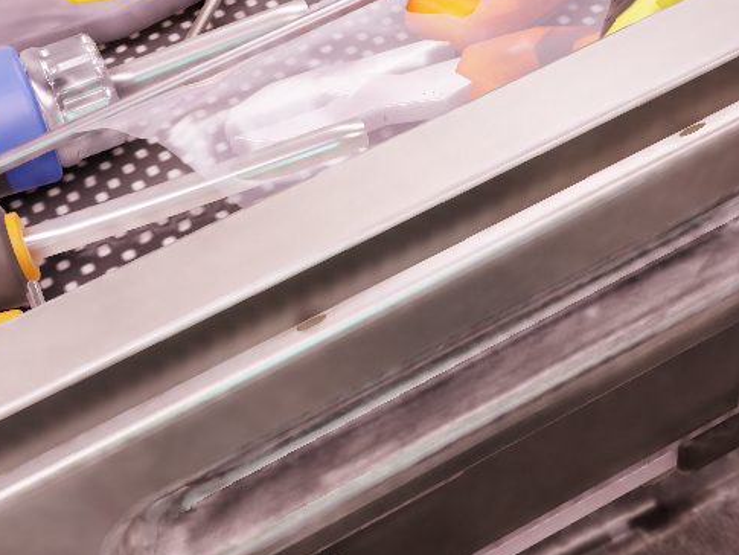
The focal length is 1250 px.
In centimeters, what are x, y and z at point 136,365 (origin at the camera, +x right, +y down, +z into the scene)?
(-3.4, 1.3, 18.0)

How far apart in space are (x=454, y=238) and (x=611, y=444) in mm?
676

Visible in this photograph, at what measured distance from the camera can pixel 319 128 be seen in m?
0.26

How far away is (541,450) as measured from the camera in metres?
0.81

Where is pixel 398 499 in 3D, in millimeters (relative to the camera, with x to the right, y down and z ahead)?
(5, 42, 236)

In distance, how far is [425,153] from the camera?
0.20 metres

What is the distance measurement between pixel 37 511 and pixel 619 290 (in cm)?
11.5

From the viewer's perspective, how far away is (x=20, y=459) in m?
0.18

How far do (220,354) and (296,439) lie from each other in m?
0.04

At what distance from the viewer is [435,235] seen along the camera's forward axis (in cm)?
19.4

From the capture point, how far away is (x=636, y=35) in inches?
8.15

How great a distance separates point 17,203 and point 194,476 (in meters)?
0.12

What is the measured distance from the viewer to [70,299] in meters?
0.19

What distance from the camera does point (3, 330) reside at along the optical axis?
18.4 cm

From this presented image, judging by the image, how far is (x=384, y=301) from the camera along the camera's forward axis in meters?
0.19

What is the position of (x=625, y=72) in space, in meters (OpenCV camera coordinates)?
(0.041, -0.033, 0.201)

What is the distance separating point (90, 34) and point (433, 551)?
0.57 meters
